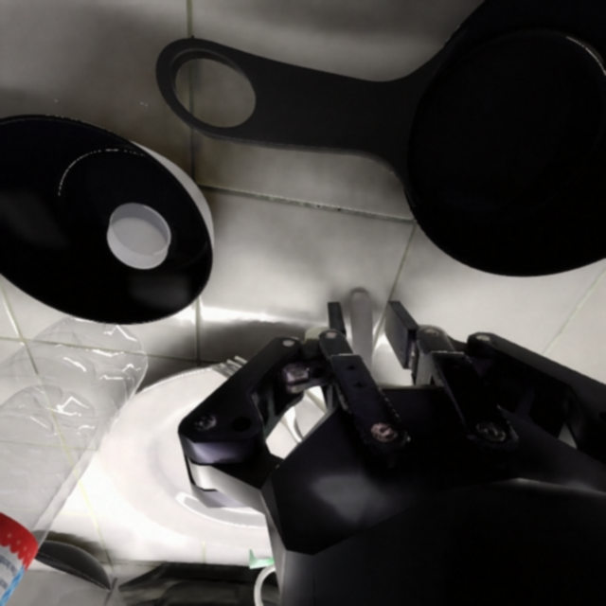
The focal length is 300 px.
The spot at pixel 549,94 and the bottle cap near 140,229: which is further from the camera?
The bottle cap near 140,229 is farther.
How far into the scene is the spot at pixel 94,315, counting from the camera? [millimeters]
Its depth is about 136 mm.
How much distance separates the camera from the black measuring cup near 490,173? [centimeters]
Close to 12.4 cm.
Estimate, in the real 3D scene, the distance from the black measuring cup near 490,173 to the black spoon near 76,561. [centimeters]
About 48.7 cm.
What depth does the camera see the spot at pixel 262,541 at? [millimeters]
The spot at pixel 262,541 sits about 281 mm away.
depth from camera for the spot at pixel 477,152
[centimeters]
Looks like 12.0 cm.
